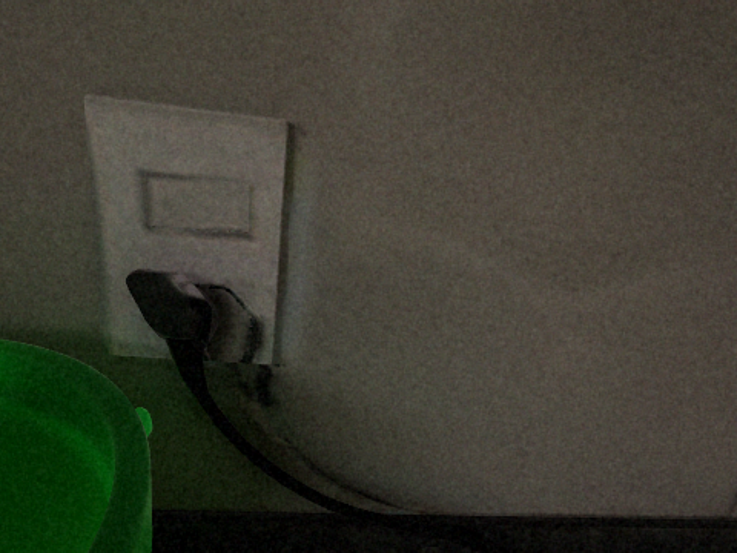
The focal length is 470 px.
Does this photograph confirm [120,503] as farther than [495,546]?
No

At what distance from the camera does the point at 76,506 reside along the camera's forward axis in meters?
0.171

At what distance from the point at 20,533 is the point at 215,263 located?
0.431ft

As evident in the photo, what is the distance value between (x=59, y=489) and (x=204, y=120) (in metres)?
0.151

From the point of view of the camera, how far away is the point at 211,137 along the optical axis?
189 mm

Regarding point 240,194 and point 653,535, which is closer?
point 240,194

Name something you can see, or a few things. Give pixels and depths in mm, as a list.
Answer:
- black power cord [166, 291]: 188 mm

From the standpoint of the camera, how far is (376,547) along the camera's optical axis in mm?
275

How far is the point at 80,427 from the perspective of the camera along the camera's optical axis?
0.536 feet

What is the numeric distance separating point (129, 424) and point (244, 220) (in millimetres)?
93

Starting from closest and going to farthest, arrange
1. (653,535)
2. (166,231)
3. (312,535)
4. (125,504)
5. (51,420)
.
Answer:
1. (125,504)
2. (51,420)
3. (166,231)
4. (312,535)
5. (653,535)

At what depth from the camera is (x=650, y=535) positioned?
0.294 meters

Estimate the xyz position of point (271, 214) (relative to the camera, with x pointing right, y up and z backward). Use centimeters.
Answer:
(-4.2, 2.7, -20.2)

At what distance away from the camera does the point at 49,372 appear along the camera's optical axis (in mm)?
166

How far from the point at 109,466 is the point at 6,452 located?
0.227 ft

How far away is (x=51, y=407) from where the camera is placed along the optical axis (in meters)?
0.171

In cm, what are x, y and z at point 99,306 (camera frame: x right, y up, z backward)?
(-12.0, -1.3, -20.9)

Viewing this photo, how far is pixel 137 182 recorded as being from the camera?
19.2 centimetres
